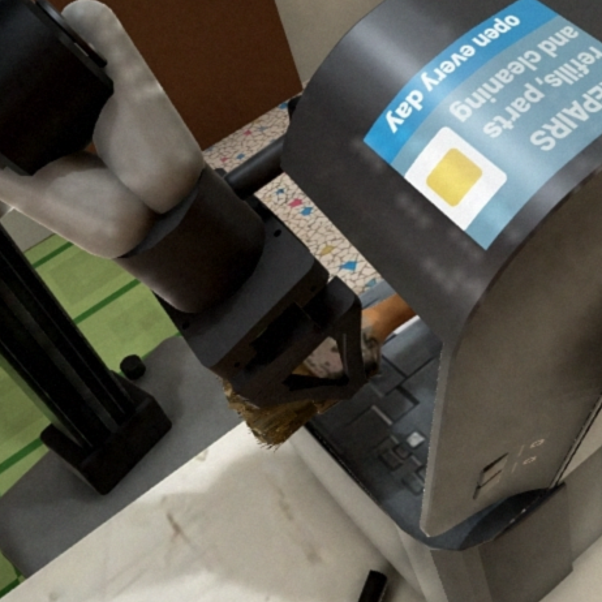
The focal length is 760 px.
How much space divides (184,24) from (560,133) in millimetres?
2021

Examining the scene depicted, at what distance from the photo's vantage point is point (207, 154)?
2240 millimetres

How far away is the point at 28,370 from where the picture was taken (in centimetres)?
103.6

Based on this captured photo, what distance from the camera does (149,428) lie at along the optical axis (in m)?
1.233

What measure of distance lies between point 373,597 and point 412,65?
1.167 feet

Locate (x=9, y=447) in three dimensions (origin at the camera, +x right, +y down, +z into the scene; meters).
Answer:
(-0.617, 0.311, 1.644)

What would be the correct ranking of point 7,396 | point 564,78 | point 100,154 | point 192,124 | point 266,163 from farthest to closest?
point 192,124 > point 7,396 > point 266,163 > point 100,154 > point 564,78

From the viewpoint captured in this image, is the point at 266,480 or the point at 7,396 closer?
the point at 266,480

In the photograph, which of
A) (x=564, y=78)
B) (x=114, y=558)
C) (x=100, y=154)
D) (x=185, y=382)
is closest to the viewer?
(x=564, y=78)

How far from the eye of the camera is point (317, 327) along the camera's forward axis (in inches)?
12.93

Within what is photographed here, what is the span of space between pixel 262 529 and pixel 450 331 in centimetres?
37.6

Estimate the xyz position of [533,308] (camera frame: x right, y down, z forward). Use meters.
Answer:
(0.061, 0.002, 0.196)

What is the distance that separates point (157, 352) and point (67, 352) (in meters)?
0.331

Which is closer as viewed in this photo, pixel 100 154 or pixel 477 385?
pixel 477 385

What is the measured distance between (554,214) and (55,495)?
3.999 ft

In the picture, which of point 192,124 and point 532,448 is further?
point 192,124

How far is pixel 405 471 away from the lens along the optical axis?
0.405 meters

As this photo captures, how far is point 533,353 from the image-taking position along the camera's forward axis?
0.226 metres

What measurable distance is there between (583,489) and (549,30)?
0.285 meters

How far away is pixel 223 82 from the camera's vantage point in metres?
2.176

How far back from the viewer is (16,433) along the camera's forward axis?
1668 mm

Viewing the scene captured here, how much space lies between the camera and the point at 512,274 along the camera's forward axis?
0.173 meters

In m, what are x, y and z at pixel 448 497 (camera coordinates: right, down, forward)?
(0.059, 0.078, 0.300)
